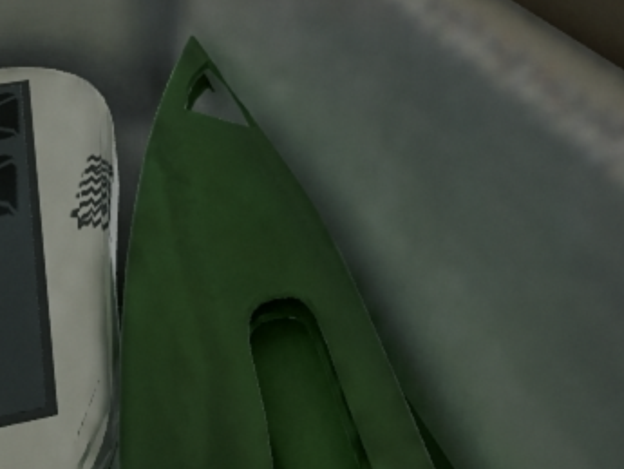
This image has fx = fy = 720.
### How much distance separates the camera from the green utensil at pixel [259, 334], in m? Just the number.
0.076

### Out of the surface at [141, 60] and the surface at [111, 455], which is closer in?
surface at [111, 455]

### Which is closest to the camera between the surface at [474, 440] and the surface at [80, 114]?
surface at [474, 440]

